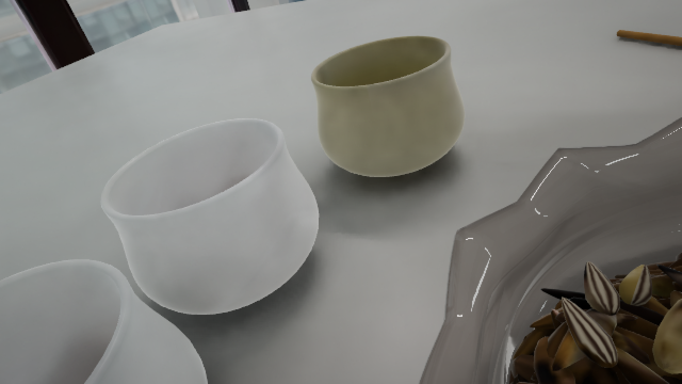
Query: Checking: how far is the wooden chopstick at pixel (648,36) from my camera right now, in cm? No need to be exact.
Result: It's about 28cm away.
Query: Which is the more faraway one, point (466,142) or the striped sunflower seed at pixel (598,350)?
Result: Point (466,142), by depth.
Query: I'd like the distance from the camera to point (134,195). Measure in cm. No need to be exact.
Result: Approximately 17cm.
Query: Find the distance between the white cup at pixel (200,210) and the camera. Measure in cm. No need to be exact.
Result: Roughly 13cm from the viewpoint.
Query: I want to know how far the white cup at pixel (200,210) is from point (401,366). Measure in cm. No need to be exact.
Result: Somewhere around 8cm.
Query: Tell me how far into the scene point (404,169) sits, measured from the camera. Measure in cm. No need to be exact.
Result: Maybe 20cm.
Query: What depth does the camera see point (401,366) at, in cm? No need to be exact.
Result: About 13cm from the camera.
